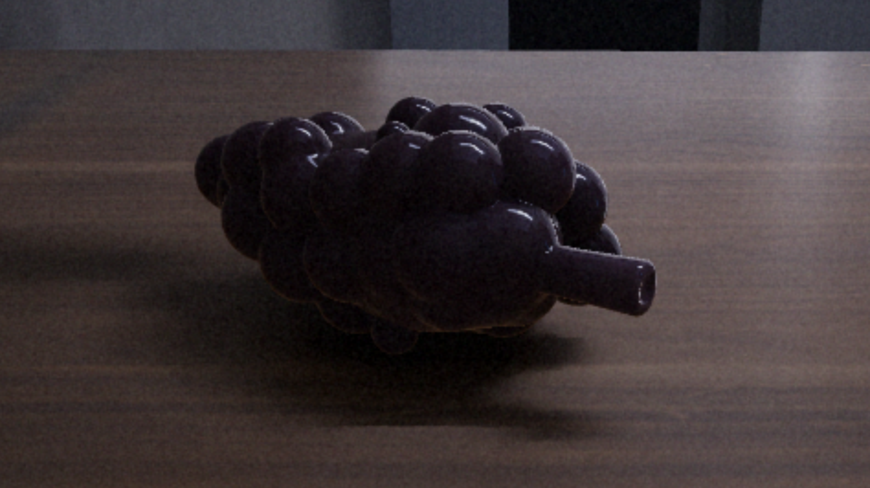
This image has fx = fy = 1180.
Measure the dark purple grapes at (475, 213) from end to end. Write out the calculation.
True span ≈ 9.6 cm
Edges: (238, 251), (607, 193)
Span in pixels = √((607 - 238)² + (251 - 193)²) = 374 px
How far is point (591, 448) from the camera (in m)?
0.256
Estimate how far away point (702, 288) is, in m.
0.338
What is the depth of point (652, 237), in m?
0.377
